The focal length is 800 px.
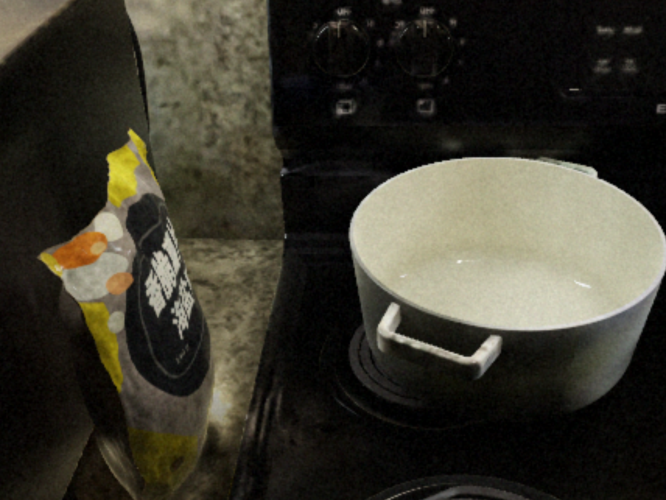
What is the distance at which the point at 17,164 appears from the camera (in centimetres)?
55.9

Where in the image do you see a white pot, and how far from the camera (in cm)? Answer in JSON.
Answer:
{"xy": [462, 281], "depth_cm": 75.8}

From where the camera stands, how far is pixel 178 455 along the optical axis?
2.036ft

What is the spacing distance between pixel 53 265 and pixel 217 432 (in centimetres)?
29.2

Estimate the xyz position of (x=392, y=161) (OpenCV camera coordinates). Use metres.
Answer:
(0.060, -0.090, 0.809)

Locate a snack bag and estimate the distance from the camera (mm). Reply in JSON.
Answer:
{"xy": [140, 355], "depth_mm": 555}

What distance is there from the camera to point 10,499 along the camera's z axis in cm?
55.6

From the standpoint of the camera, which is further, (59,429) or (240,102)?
(240,102)

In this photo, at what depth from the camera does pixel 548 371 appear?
0.567 meters

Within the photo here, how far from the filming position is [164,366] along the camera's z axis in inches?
22.67

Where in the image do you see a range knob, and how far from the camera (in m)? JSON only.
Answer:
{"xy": [347, 39], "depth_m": 0.689}

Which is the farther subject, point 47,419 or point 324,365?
point 324,365

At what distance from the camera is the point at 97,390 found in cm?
57.5

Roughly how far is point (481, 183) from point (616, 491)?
29.9cm

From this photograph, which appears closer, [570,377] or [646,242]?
[570,377]

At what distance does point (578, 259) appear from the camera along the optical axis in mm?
740

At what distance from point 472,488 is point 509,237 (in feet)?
0.925

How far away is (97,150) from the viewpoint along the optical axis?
704 mm

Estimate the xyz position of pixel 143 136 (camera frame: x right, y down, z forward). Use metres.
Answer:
(-0.197, -0.118, 0.830)

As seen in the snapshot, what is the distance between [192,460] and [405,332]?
0.210m
